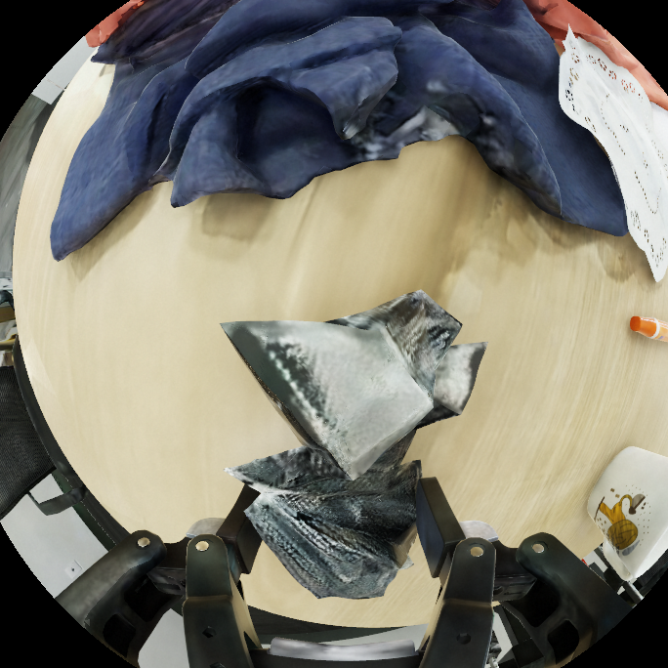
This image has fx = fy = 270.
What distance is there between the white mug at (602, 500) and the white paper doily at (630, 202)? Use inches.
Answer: 9 inches
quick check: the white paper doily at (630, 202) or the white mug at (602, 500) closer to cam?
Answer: the white paper doily
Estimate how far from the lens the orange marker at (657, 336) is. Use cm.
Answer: 10 centimetres
